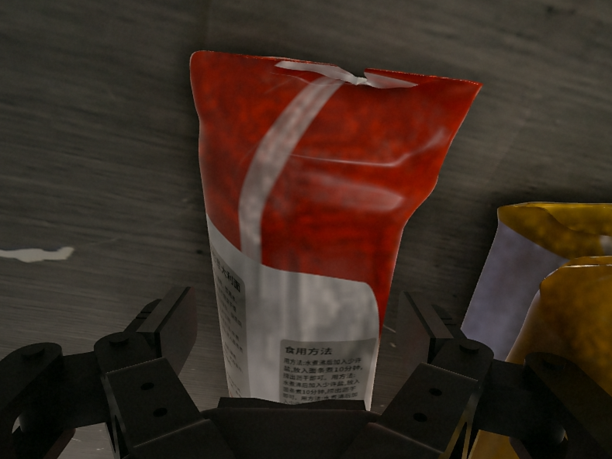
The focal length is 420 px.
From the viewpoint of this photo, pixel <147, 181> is 14 centimetres away.
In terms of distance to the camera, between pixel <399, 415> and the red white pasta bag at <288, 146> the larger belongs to the red white pasta bag at <288, 146>.
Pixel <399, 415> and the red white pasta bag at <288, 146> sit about 6 centimetres from each other.
